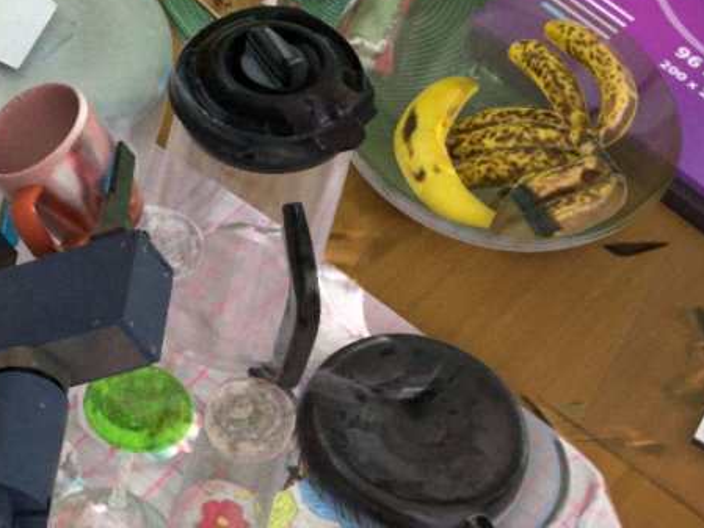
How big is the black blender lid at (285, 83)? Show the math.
Real span ≈ 14.1 cm
Edge pixels: (185, 129), (357, 51)
Span in the image = sqrt((357 - 185)^2 + (129 - 51)^2) = 189 px
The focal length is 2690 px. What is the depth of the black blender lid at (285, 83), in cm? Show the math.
Depth = focal length * real span / span in the image = 2690 * 14.1 / 189 = 200.7 cm
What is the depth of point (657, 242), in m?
2.203
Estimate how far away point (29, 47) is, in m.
1.993
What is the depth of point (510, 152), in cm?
214.5
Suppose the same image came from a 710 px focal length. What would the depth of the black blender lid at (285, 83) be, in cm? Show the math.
Depth = focal length * real span / span in the image = 710 * 14.1 / 189 = 53.0 cm
